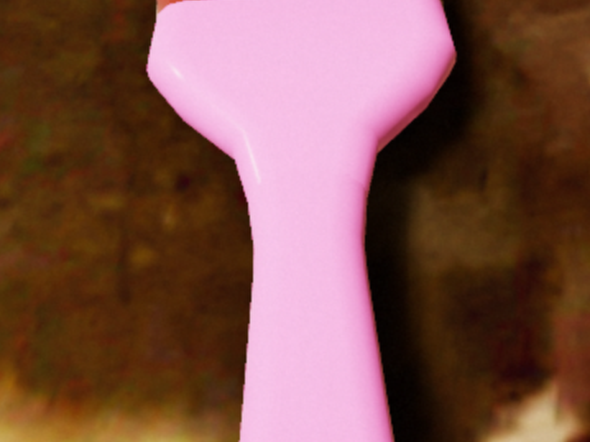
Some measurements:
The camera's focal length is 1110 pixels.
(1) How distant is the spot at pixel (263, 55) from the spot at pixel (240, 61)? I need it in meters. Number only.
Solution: 0.003
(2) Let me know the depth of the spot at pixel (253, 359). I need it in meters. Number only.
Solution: 0.119
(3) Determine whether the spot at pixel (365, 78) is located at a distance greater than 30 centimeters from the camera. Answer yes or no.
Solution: no
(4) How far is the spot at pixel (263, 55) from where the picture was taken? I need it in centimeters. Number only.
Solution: 13.7
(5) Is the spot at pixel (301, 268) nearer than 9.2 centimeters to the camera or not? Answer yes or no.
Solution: no
